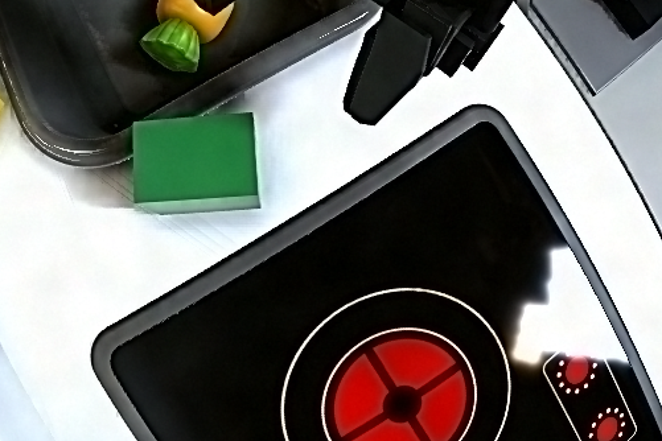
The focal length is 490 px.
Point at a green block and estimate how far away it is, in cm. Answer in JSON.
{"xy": [212, 181], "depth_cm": 14.9}
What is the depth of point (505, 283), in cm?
17.7
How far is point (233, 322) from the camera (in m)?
0.172
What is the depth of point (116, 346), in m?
0.168
